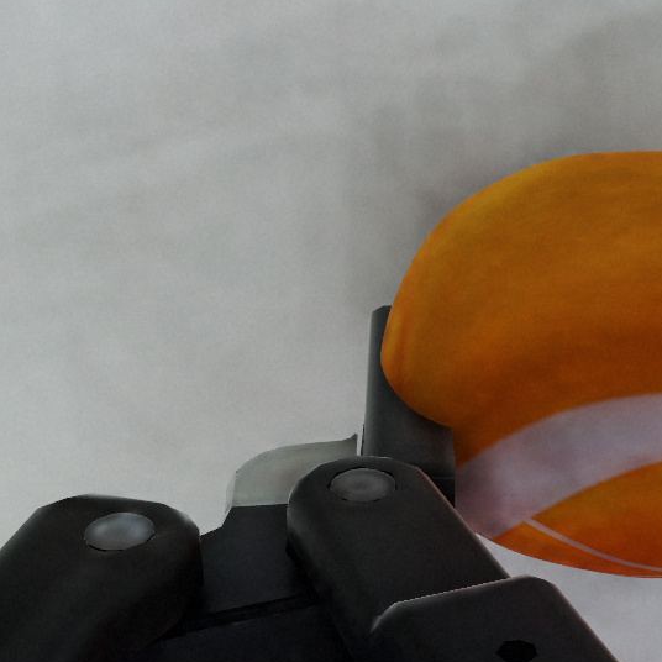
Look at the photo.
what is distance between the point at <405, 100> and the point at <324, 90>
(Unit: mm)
10mm
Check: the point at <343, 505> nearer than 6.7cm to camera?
no
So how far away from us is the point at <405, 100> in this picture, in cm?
19.2cm
